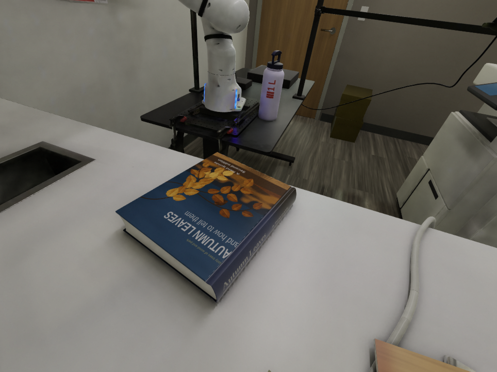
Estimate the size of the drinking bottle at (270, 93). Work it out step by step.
Physical size ≈ 21.3 cm
Opposite edges: (267, 120), (274, 69)
Apparent size = √((274 − 267)² + (120 − 69)²) = 51 px
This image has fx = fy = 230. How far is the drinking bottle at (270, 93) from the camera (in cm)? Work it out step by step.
Distance = focal length × physical size / apparent size = 230 × 21.3 / 51 = 96.1 cm
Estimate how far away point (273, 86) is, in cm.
96.2
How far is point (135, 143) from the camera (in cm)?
57.6
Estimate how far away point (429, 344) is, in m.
0.279
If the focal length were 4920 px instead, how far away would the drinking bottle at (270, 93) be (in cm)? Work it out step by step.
Distance = focal length × physical size / apparent size = 4920 × 21.3 / 51 = 2054.8 cm
